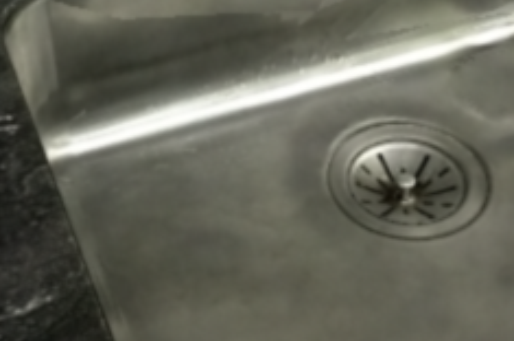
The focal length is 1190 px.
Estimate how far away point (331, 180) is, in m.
0.871
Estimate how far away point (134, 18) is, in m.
0.856
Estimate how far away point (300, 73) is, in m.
0.931
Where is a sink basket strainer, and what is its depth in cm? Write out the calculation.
Pixel: (410, 182)
Edge pixels: (348, 182), (465, 182)
Span in pixels = 465 - 348 = 117 px
True span ≈ 8.4 cm
Depth = focal length × true span / span in pixels = 1190 × 8.4 / 117 = 85.4 cm
